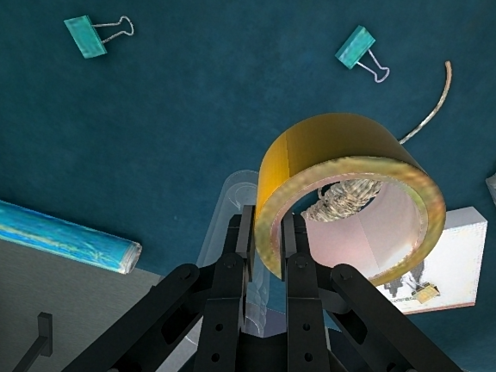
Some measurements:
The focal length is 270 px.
how far do I still have to push forward to be even with the long thin cord at pixel (407,137)
=> It's 16.3 cm.
For alignment with the long thin cord at pixel (407,137), would you move the gripper left or right?
=> From what I can see, right.
Is the blue plastic wrapped roll at pixel (58,238) right of the gripper or left of it?
=> Left, that's it.
